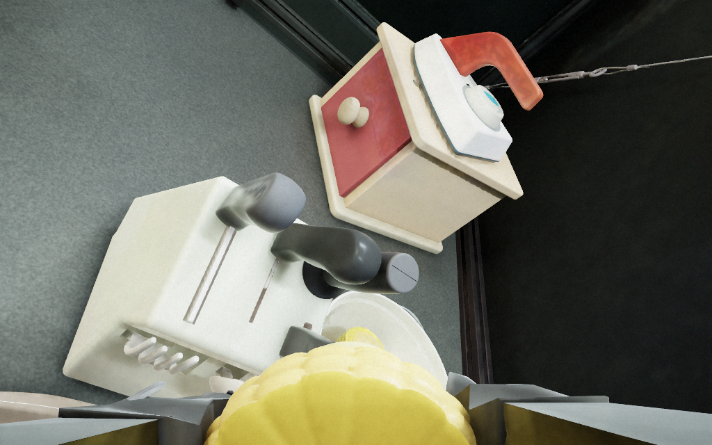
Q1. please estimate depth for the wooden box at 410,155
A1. 0.459m

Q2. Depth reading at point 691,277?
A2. 0.416m

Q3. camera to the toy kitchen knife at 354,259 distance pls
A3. 0.189m

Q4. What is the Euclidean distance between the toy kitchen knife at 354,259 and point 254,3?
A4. 0.490m

